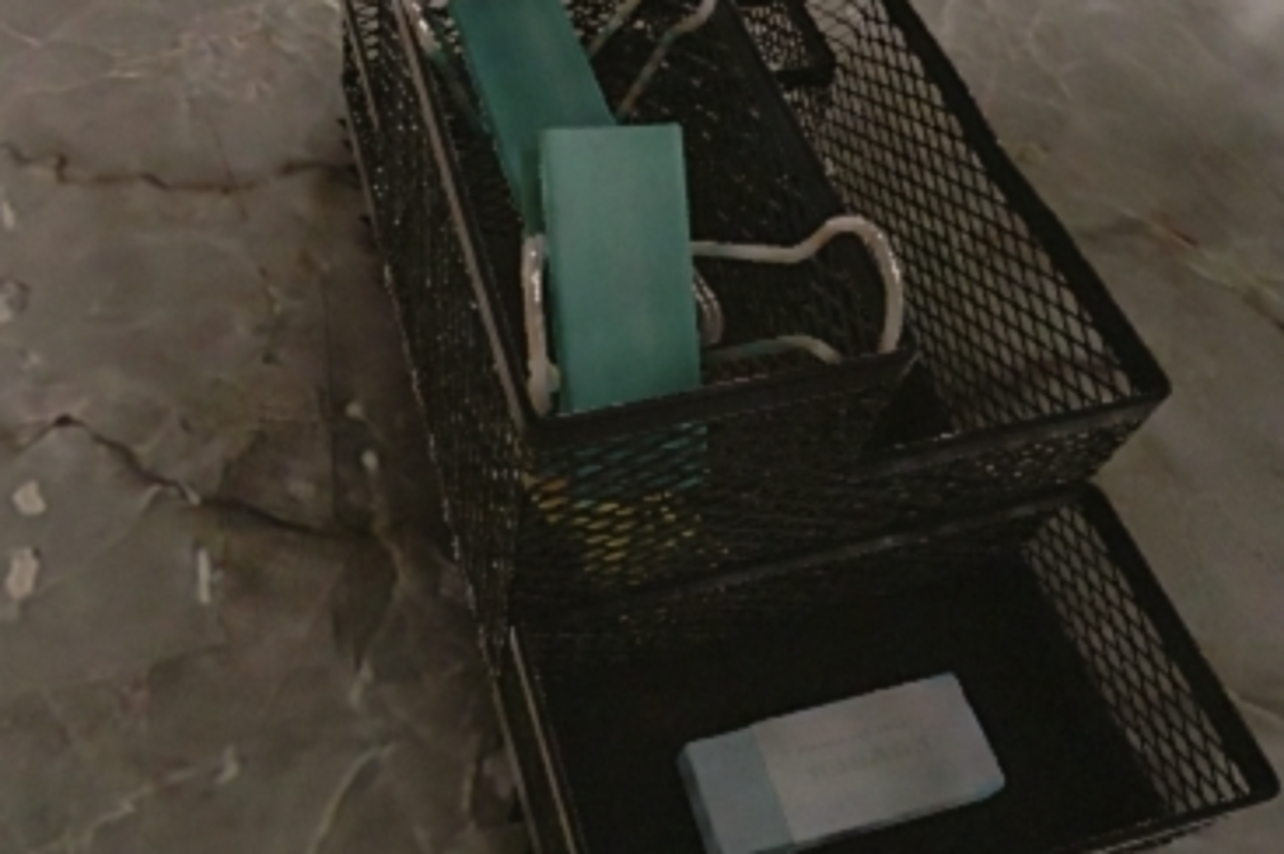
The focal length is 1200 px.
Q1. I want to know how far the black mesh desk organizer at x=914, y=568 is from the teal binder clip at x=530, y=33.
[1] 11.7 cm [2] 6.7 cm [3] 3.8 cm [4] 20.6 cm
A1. 1

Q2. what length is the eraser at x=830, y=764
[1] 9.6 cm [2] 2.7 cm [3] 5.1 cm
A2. 3

